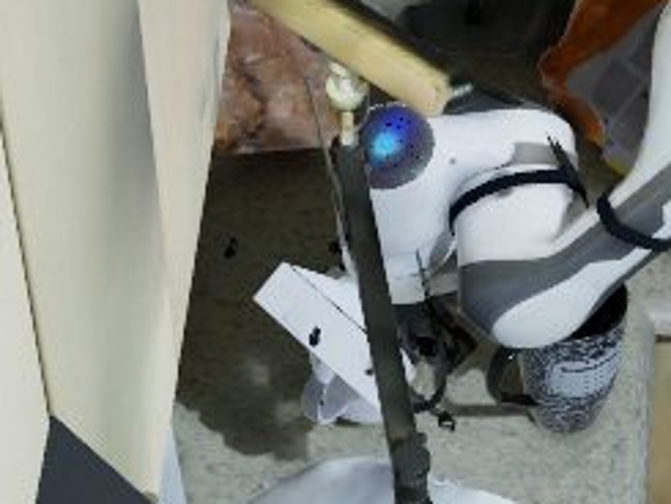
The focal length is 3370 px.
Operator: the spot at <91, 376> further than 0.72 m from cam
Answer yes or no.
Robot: Yes
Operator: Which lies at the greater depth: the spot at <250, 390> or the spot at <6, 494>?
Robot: spot at <250, 390>
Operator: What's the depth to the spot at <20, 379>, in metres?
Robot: 1.54
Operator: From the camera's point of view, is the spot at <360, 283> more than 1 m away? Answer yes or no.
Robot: Yes
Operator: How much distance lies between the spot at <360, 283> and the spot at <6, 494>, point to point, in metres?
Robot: 0.71
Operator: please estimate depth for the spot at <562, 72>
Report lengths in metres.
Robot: 2.86
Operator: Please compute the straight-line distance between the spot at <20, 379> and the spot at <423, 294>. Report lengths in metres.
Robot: 1.00
